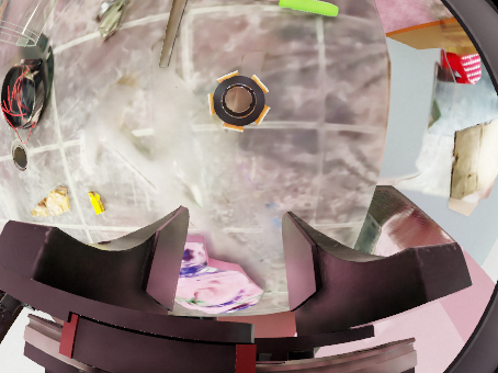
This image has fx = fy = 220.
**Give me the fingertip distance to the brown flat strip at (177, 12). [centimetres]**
22.0 centimetres

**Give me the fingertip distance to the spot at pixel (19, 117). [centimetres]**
37.0 centimetres

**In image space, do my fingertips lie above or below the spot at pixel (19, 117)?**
below

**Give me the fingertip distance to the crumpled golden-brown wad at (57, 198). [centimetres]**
30.3 centimetres

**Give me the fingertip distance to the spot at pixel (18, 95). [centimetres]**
37.6 centimetres

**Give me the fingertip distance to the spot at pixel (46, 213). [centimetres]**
36.5 centimetres

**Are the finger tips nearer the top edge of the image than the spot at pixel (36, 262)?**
yes

